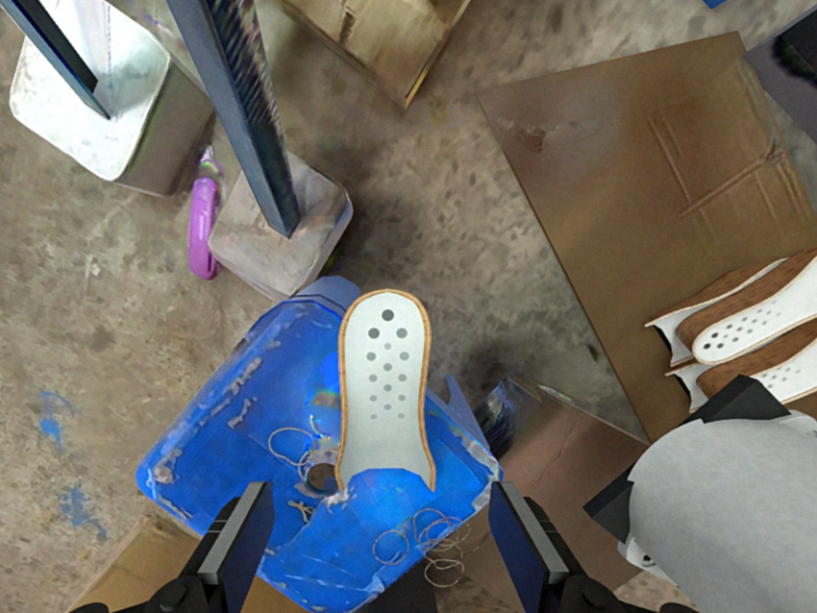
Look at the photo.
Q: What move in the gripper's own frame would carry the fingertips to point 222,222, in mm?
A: To get to point 222,222: 175 mm left, 136 mm up and 250 mm forward.
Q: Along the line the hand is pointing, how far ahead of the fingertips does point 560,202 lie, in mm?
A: Point 560,202 is 321 mm ahead.
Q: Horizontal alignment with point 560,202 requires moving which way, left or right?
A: Right.
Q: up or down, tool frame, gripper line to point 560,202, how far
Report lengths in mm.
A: Looks like 170 mm up.
